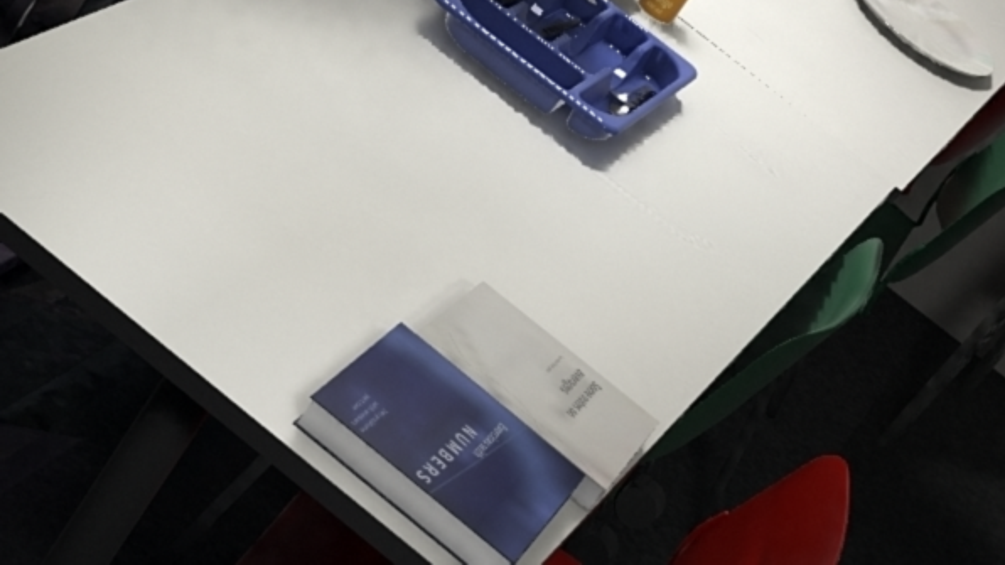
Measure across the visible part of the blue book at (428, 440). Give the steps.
Actual size ≈ 23.8 cm
Edges: (342, 369), (540, 532)
Size in pixels = sqrt((540 - 342)^2 + (532 - 369)^2) = 256 px
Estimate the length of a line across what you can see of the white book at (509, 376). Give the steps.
Actual size ≈ 23.8 cm
Edges: (435, 317), (623, 467)
Size in pixels = sqrt((623 - 435)^2 + (467 - 317)^2) = 241 px
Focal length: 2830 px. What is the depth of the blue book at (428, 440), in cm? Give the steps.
Depth = focal length * actual size / size in pixels = 2830 * 23.8 / 256 = 263.1 cm
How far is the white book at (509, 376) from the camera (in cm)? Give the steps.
Depth = focal length * actual size / size in pixels = 2830 * 23.8 / 241 = 279.5 cm
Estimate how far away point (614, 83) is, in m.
3.60
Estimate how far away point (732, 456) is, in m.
4.27
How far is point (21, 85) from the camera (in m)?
2.78
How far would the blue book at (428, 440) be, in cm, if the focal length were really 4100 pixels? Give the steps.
Depth = focal length * actual size / size in pixels = 4100 * 23.8 / 256 = 381.2 cm
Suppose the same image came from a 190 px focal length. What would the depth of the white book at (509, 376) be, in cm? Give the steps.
Depth = focal length * actual size / size in pixels = 190 * 23.8 / 241 = 18.8 cm
